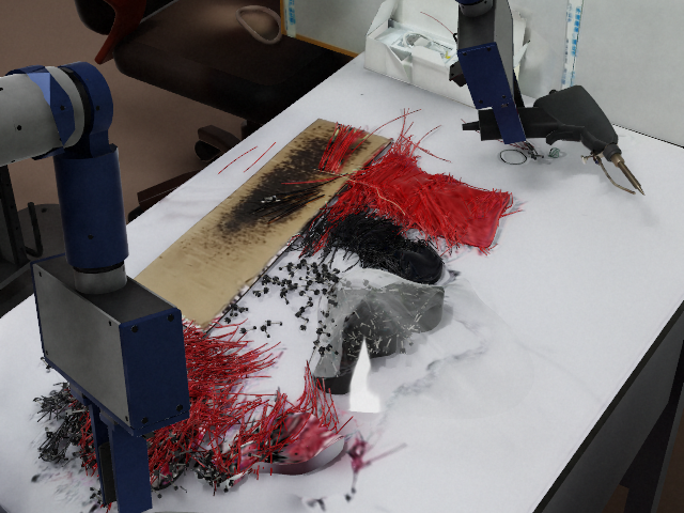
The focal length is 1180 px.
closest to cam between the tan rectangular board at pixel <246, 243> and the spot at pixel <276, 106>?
the tan rectangular board at pixel <246, 243>
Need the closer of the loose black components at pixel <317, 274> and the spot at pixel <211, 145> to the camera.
the loose black components at pixel <317, 274>
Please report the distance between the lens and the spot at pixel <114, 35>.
227 cm
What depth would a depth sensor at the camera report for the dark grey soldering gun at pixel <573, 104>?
143 cm
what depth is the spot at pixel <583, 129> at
140 cm
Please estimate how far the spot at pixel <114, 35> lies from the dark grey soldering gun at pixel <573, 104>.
114 cm
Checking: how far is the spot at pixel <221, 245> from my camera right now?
134 cm
